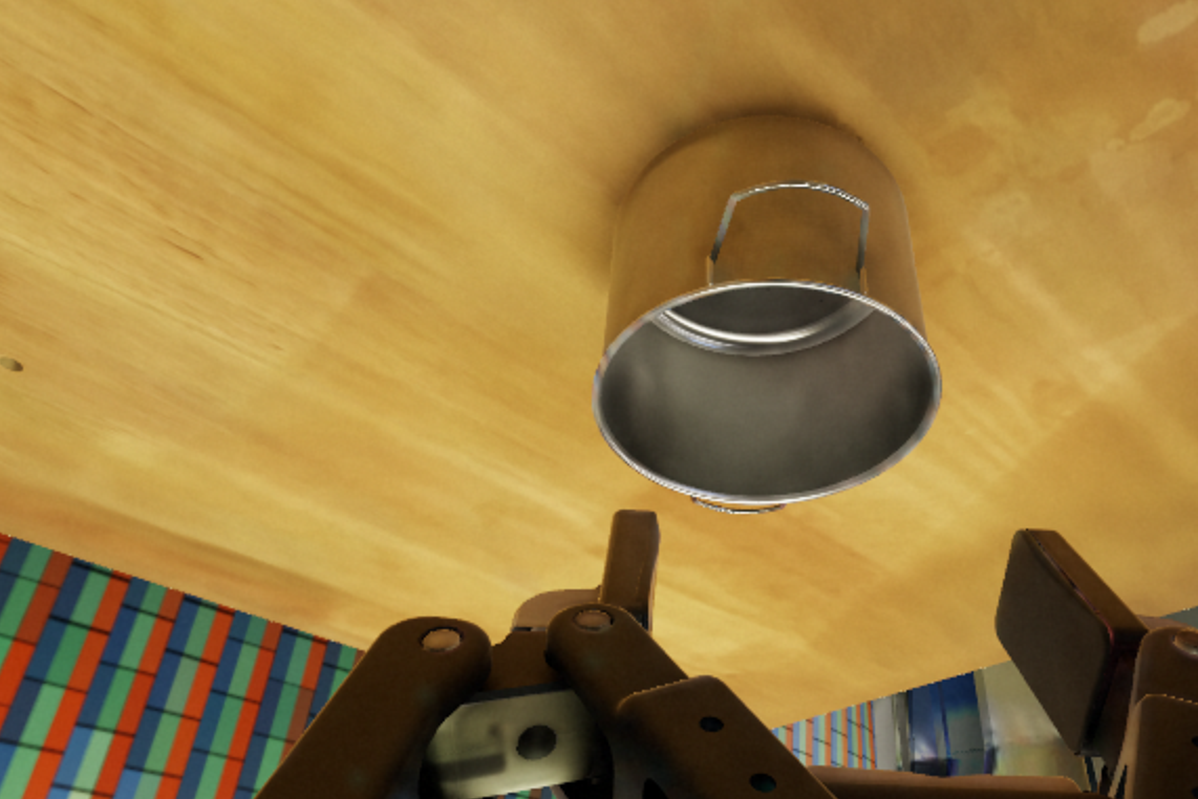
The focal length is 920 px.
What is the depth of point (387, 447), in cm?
39.1
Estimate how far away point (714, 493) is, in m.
0.291
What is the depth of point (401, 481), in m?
0.413
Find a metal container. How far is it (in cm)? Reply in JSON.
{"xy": [781, 284], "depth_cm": 21.3}
